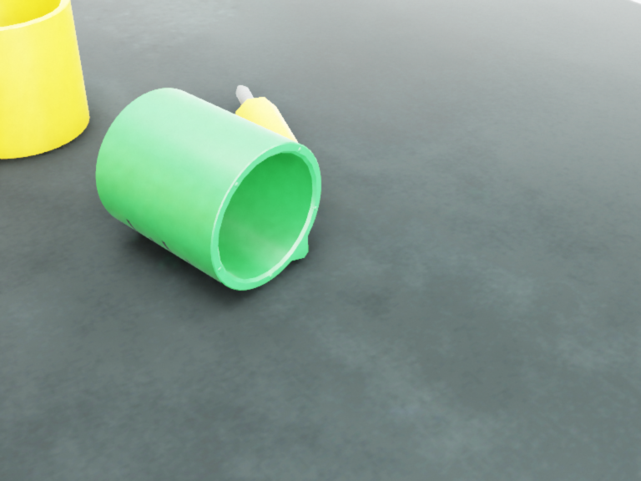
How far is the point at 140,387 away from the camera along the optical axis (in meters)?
0.178

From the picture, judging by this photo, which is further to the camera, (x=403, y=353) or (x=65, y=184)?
(x=65, y=184)

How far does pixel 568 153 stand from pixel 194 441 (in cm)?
16.7

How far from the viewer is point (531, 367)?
0.612 ft

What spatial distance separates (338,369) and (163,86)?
0.526ft

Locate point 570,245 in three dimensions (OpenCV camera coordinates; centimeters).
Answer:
(7.2, 0.2, 22.6)

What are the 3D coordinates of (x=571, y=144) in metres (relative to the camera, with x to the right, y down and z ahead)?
(0.087, -0.033, 0.273)

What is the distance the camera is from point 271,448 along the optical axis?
0.166m

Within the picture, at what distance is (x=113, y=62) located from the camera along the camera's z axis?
1.043 feet

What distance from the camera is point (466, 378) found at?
0.601ft

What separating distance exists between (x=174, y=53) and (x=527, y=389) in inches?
8.37

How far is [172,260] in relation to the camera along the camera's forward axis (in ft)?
0.708

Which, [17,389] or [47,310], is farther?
[47,310]

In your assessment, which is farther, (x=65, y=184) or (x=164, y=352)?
(x=65, y=184)

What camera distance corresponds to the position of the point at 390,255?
22.0 centimetres

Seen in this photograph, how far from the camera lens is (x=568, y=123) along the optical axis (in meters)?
0.286

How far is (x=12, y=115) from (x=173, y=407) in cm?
12.3
